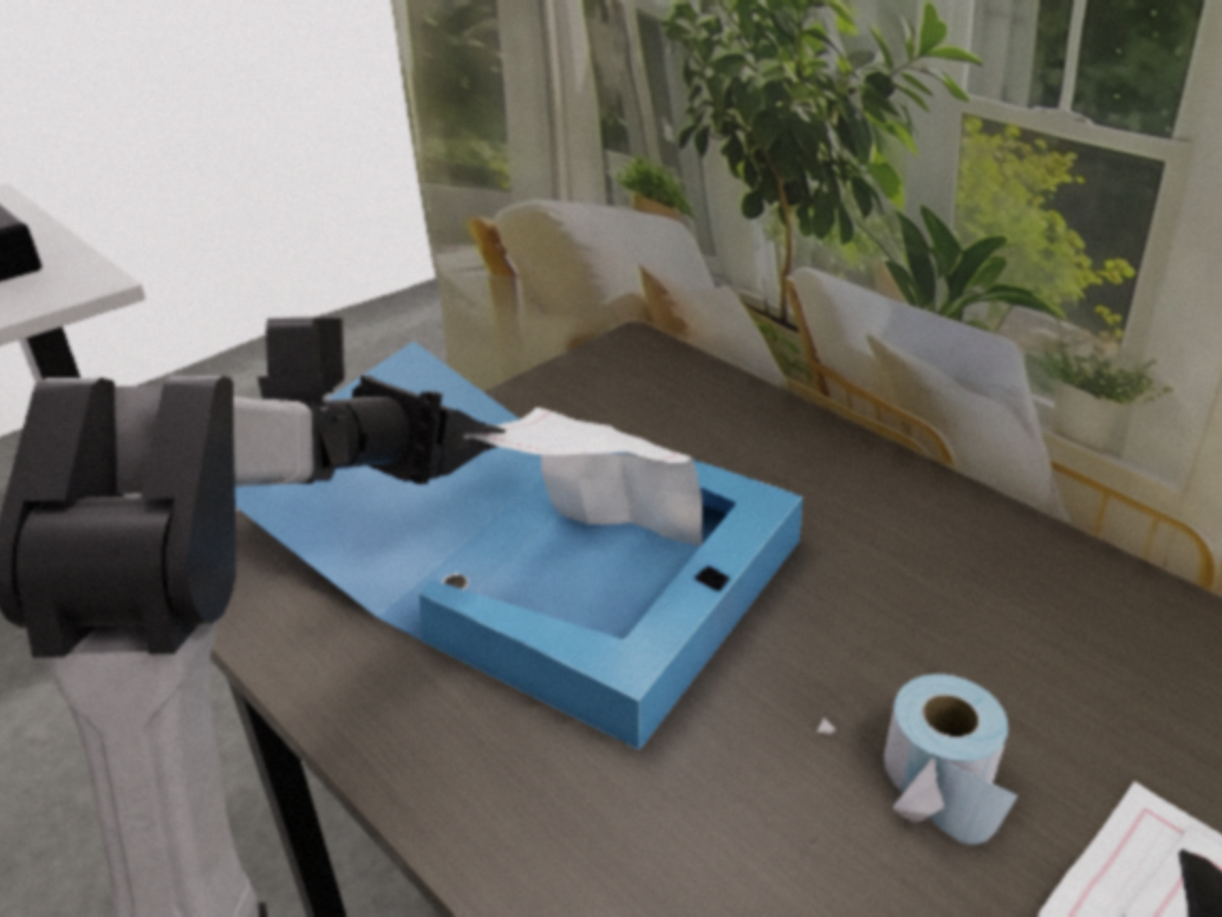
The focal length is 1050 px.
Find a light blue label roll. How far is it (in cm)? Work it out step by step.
Pixel: (964, 780)
Edge pixels: (938, 675), (956, 840)
Size in pixels = √((956 − 938)² + (840 − 675)²) = 166 px
Real size ≈ 12.6 cm
Depth = focal length × real size ÷ size in pixels = 1050 × 12.6 ÷ 166 = 79.7 cm
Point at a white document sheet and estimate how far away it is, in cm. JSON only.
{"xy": [652, 499], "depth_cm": 105.5}
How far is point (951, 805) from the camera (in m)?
0.792
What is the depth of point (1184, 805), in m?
0.824
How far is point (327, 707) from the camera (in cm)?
90.2
